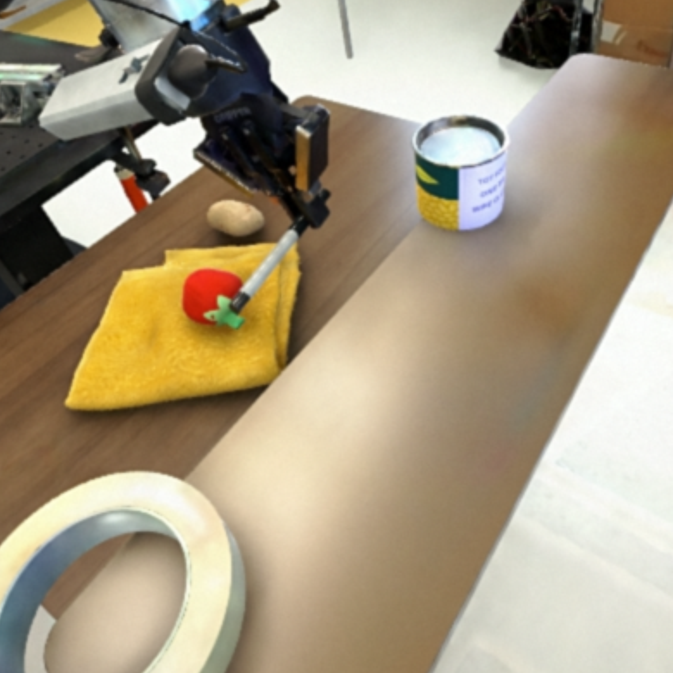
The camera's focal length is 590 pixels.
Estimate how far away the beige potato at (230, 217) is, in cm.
62.2
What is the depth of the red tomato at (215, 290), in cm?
50.4
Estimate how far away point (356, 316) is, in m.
0.371
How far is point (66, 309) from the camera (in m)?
0.588
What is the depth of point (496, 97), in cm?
218.8
